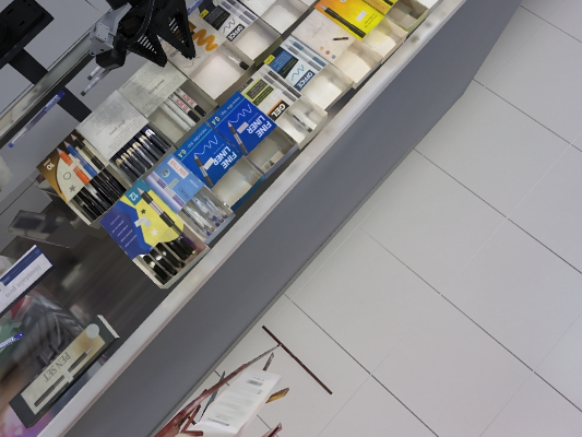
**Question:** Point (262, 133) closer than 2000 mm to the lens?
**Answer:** Yes.

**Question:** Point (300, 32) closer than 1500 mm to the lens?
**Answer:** Yes.

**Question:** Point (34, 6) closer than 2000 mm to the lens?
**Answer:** Yes.

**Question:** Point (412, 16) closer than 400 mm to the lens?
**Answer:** No.

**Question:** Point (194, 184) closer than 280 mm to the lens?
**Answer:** No.

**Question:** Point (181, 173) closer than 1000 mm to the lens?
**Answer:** Yes.

